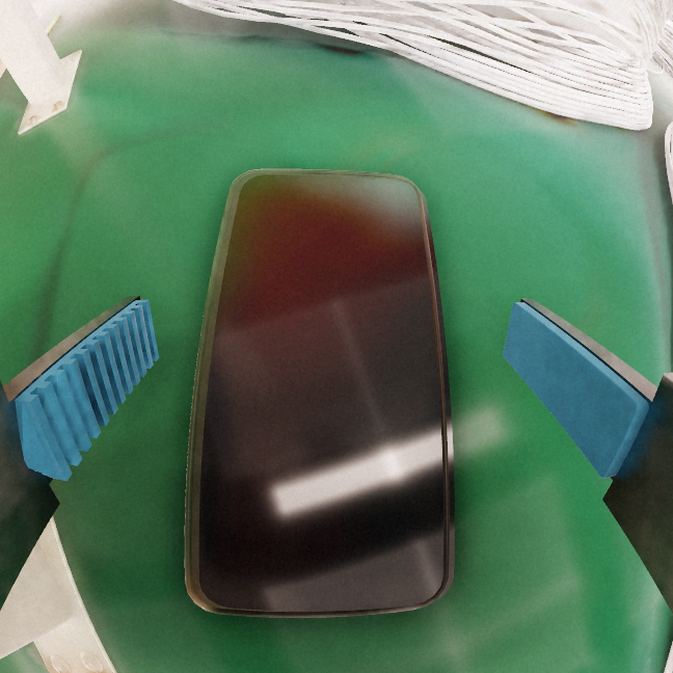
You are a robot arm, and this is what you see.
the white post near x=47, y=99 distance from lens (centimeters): 16.2
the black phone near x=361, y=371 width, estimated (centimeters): 8.1
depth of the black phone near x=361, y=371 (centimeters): 11.3
